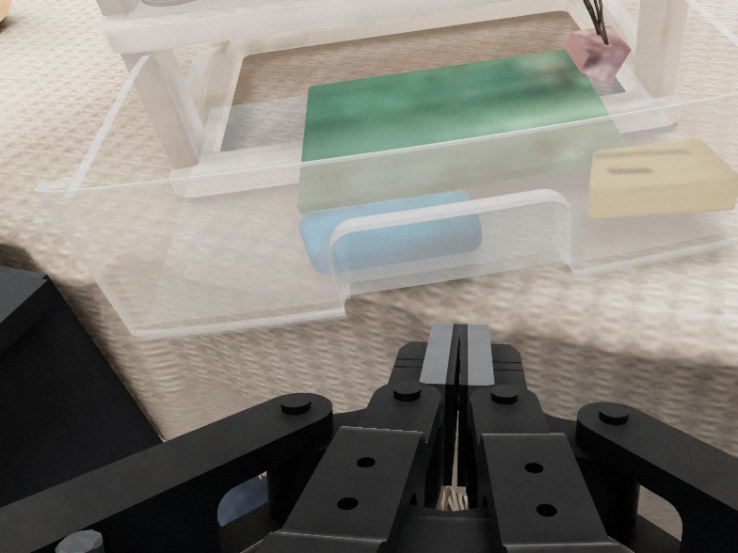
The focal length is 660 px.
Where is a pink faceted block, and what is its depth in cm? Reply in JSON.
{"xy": [599, 62], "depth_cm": 27.9}
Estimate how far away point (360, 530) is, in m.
0.073
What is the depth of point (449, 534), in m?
0.082
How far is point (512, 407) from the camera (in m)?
0.113
